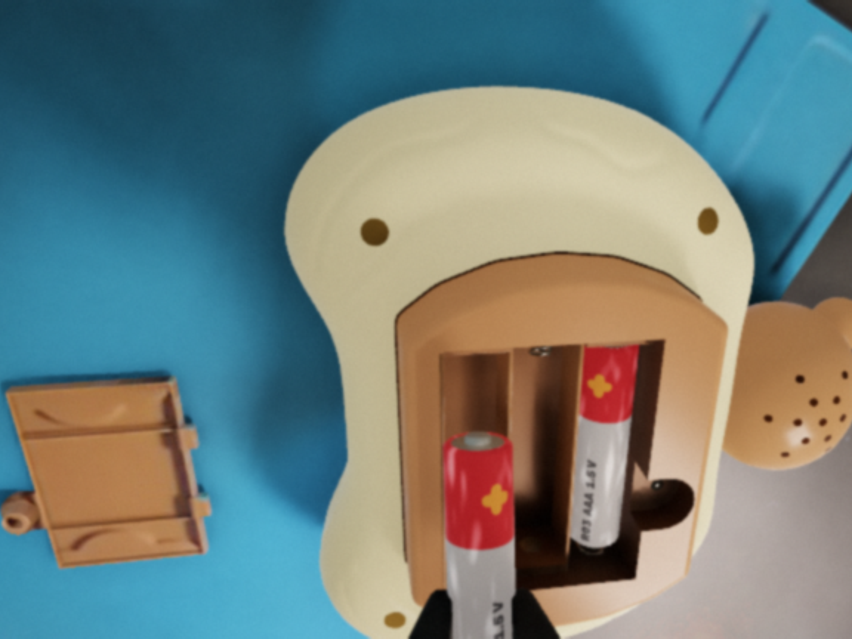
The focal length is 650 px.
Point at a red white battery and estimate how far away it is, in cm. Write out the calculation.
Position in the image: (487, 508)
Opposite edges: (445, 536), (514, 534)
Size in pixels = √((514 − 445)² + (536 − 534)²) = 69 px
True size ≈ 1.0 cm
Depth = focal length × true size / size in pixels = 650 × 1.0 / 69 = 9.4 cm
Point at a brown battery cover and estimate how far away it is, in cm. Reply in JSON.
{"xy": [89, 460], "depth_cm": 15.2}
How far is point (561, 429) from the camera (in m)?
0.126
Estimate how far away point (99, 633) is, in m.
0.173
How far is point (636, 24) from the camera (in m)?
0.136
